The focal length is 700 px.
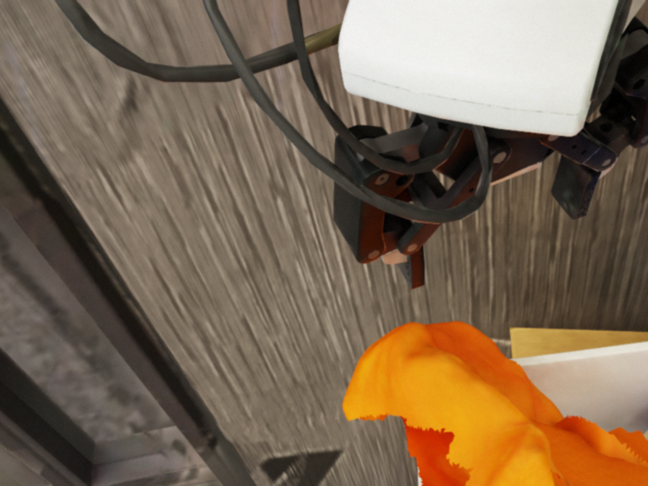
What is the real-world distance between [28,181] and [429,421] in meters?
0.45

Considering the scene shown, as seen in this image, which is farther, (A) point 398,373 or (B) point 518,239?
(B) point 518,239

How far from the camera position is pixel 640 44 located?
0.28m

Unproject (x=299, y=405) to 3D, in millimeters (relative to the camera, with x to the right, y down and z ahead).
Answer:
(-33, 218, 945)

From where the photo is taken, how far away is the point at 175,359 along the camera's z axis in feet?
2.77

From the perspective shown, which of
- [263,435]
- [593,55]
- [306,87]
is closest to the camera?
[593,55]

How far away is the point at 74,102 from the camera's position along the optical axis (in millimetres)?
551

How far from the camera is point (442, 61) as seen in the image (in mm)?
165

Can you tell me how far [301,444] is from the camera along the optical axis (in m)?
1.04

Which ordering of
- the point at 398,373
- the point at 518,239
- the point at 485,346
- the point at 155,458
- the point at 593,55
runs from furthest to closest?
the point at 155,458 → the point at 518,239 → the point at 485,346 → the point at 398,373 → the point at 593,55

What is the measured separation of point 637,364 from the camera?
19.35 inches

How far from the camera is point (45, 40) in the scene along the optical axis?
0.51 m

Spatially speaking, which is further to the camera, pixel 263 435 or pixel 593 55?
pixel 263 435

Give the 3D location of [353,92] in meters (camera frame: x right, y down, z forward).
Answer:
(0.008, -0.040, 0.185)

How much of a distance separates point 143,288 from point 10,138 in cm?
20.5

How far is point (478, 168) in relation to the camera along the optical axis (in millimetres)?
280

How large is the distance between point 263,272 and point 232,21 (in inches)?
11.42

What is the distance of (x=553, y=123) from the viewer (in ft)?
0.54

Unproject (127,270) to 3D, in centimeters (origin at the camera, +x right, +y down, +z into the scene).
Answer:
(-19.9, 2.8, 71.2)

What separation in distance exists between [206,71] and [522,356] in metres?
0.54

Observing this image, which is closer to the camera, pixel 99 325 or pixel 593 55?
pixel 593 55

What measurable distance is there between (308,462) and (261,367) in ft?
0.97

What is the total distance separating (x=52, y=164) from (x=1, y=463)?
3.099 ft
